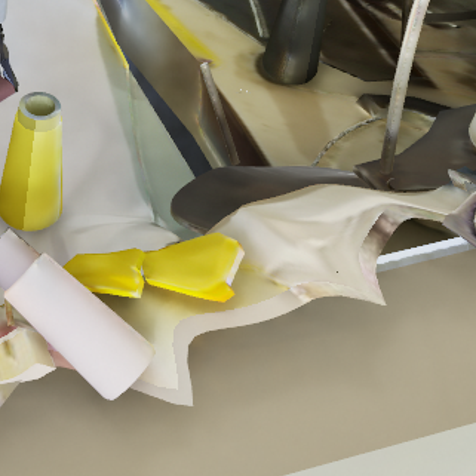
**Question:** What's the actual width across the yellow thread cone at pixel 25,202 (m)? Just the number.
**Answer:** 0.04

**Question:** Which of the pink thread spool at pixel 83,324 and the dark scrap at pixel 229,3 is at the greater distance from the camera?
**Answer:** dark scrap

